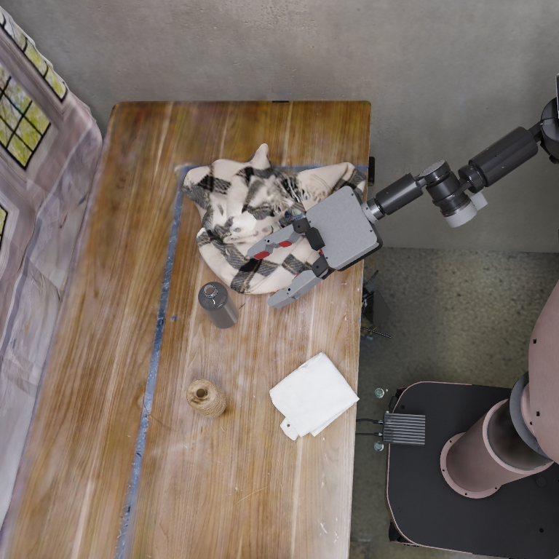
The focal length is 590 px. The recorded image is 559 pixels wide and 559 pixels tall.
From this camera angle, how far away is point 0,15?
4.109 ft

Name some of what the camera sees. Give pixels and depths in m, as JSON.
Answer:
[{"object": "brown twine spool", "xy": [211, 396], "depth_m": 1.229}, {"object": "white folded cloth", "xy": [316, 397], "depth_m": 1.293}, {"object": "dark grey bottle", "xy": [224, 314], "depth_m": 1.312}]

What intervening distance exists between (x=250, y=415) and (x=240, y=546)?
0.26 metres

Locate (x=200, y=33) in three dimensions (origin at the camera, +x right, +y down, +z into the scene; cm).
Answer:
(-19.1, -59.7, 144.1)

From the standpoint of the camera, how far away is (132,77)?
1.61 metres

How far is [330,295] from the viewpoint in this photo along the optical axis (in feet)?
4.58

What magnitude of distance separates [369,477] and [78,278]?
47.20 inches

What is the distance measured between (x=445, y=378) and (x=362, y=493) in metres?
0.50

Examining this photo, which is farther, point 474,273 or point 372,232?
point 474,273

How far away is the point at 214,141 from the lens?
5.284 ft

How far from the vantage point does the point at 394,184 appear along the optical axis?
3.807 feet

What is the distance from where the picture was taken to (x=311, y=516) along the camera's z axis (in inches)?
47.74

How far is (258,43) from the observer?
1.45 metres

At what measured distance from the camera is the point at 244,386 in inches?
52.59

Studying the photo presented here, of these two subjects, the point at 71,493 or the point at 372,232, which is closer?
the point at 372,232

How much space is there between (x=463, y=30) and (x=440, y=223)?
2.948 ft

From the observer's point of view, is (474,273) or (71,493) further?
(474,273)

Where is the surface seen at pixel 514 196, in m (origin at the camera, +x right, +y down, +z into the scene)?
(0.773, -0.273, 1.950)
